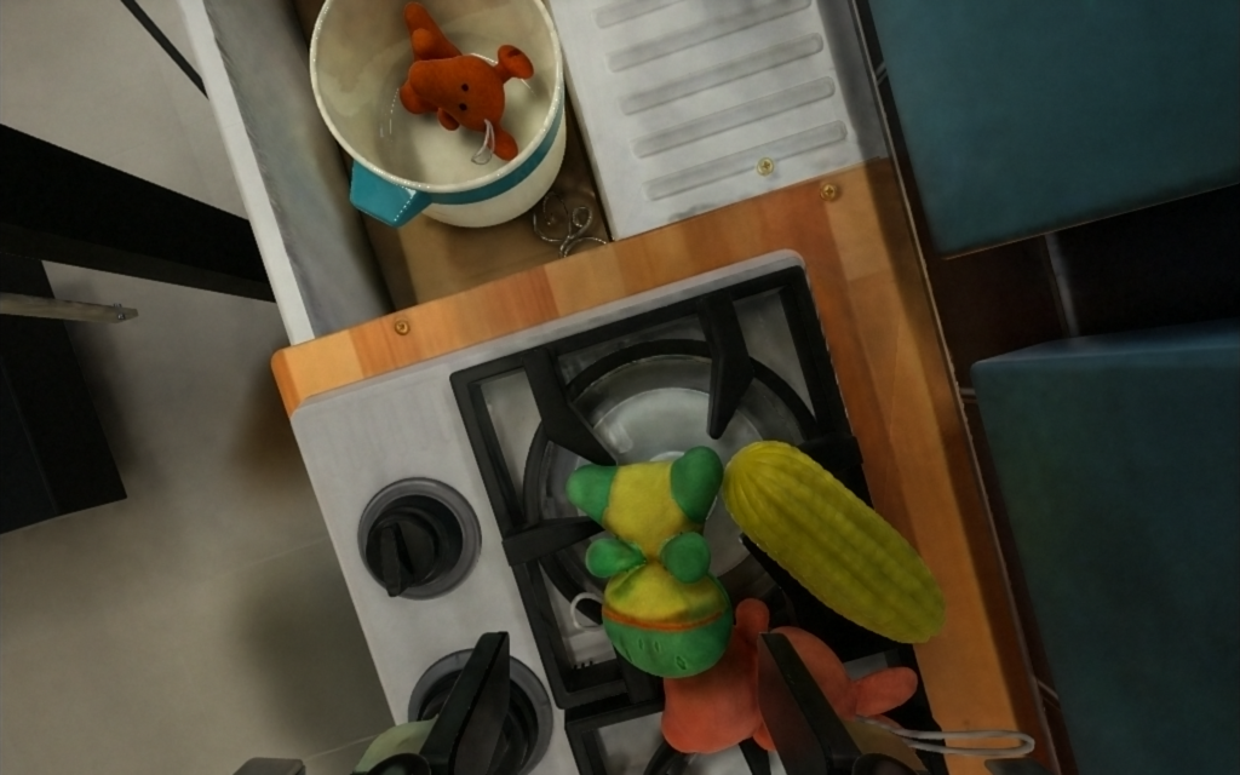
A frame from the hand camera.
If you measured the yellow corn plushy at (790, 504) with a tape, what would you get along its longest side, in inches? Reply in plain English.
The longest side of the yellow corn plushy at (790, 504) is approximately 3.4 inches.
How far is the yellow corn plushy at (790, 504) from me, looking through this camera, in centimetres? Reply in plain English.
The depth of the yellow corn plushy at (790, 504) is 11.0 centimetres.
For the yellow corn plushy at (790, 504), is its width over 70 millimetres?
nope
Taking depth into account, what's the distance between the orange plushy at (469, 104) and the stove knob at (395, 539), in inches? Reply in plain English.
The distance from the orange plushy at (469, 104) to the stove knob at (395, 539) is 8.9 inches.
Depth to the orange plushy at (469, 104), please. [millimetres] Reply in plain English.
The z-distance from the camera to the orange plushy at (469, 104) is 225 millimetres.
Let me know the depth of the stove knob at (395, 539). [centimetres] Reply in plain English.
Along the camera's viewing axis, the stove knob at (395, 539) is 14.6 centimetres out.
